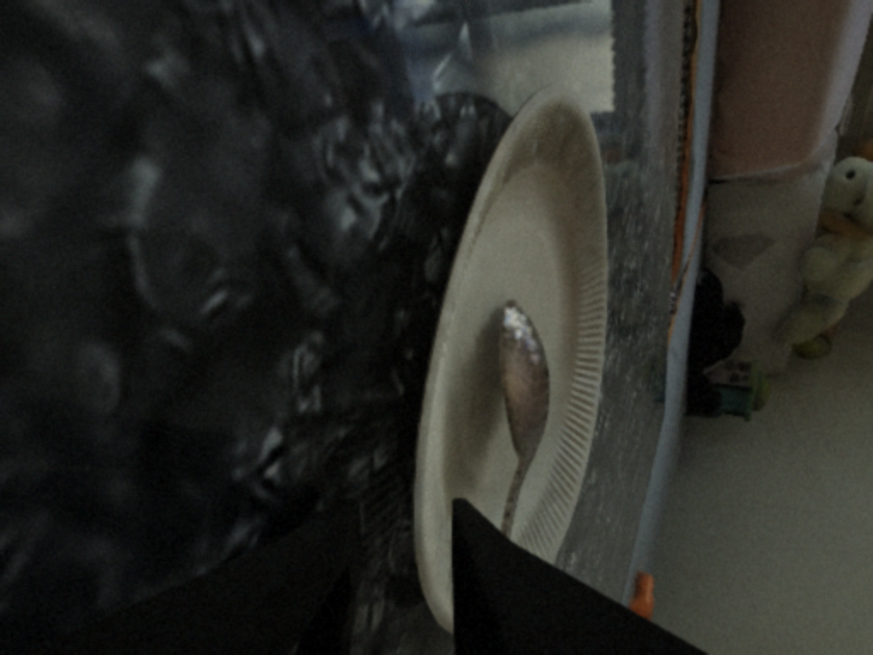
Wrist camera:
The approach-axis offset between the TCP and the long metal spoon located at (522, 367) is 5.6 centimeters.
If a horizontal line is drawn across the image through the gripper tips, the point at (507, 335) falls above it.
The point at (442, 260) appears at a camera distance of 14.8 centimeters.
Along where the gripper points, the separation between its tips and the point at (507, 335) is 5.9 centimeters.
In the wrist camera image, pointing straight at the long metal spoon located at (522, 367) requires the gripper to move up.
